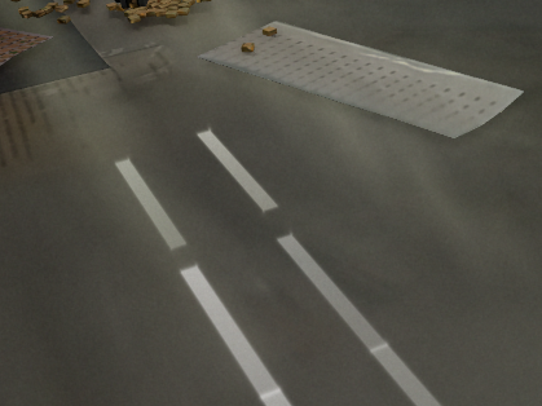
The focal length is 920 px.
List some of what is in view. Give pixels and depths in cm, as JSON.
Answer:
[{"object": "white perforated sheet", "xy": [295, 57], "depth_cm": 84.1}]

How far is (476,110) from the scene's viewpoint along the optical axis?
713 millimetres

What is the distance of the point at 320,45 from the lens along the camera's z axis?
858mm

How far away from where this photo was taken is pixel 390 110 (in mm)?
730

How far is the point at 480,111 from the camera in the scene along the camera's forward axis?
71.1cm

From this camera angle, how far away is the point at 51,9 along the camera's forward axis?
1028 mm

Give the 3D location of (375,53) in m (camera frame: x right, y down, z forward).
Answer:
(0.094, -0.134, 0.829)

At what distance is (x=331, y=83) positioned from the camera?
785 millimetres

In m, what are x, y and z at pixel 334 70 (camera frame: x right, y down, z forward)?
(0.056, -0.116, 0.807)

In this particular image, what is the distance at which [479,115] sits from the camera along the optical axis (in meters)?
0.71

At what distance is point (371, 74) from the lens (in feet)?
2.60
